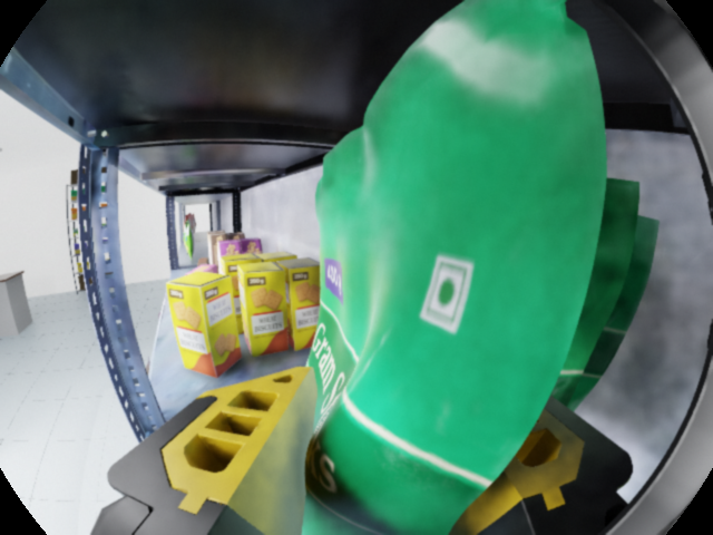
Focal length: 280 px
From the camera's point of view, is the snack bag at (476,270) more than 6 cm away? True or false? False
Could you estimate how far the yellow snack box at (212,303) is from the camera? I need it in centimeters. 41.0 cm
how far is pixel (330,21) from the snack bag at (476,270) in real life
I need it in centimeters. 15.2 cm
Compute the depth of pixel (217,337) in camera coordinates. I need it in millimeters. 424 mm
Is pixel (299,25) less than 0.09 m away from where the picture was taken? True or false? False
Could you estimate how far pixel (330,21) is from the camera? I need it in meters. 0.108 m
